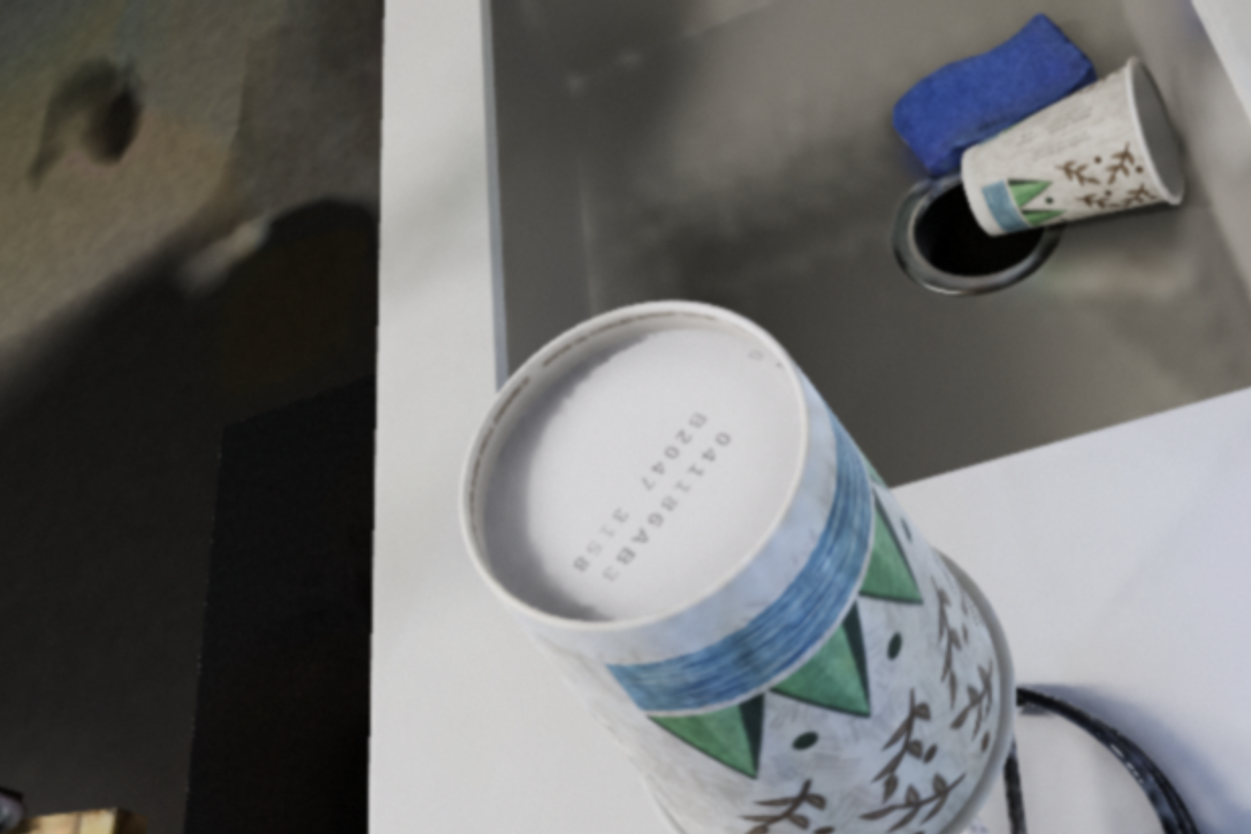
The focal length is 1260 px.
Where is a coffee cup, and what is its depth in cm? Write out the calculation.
Pixel: (1071, 162)
Edges: (961, 169), (1171, 127)
Span in the image = sqrt((1171 - 961)^2 + (169 - 127)^2) = 214 px
Actual span: about 13.3 cm
Distance from the camera = focal length * actual span / span in the image = 1260 * 13.3 / 214 = 78.3 cm
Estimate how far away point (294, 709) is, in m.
1.772
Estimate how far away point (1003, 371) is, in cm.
78.6
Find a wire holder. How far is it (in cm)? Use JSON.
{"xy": [1175, 822], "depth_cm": 44.8}
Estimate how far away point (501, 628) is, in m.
0.638
